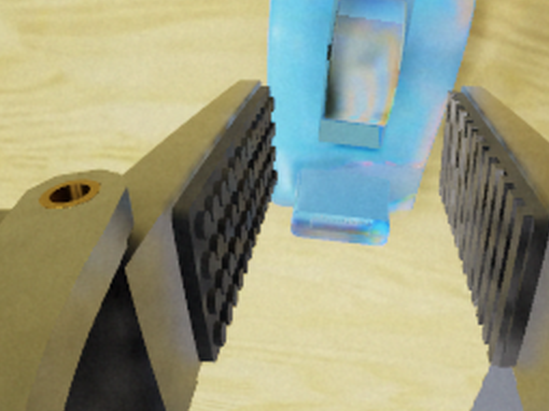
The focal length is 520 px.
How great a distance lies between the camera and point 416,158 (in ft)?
0.542

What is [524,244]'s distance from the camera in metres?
0.050

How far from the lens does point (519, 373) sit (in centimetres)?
5.5

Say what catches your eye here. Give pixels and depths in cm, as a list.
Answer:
- tape roll (356, 33): 12.5 cm

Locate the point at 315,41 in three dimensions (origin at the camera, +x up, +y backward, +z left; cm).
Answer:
(4.4, -13.5, -1.0)

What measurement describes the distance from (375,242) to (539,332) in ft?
0.364

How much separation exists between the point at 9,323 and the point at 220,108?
0.195 ft

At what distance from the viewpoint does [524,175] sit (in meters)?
0.057

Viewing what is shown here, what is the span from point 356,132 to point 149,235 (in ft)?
0.446

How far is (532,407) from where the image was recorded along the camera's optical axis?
1.95 inches

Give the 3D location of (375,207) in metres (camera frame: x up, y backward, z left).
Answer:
(-0.001, -0.164, -0.032)

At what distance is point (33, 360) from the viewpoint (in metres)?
0.026

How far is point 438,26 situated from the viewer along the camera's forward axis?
126 millimetres

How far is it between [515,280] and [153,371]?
0.129 ft

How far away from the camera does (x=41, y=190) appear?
0.047 m
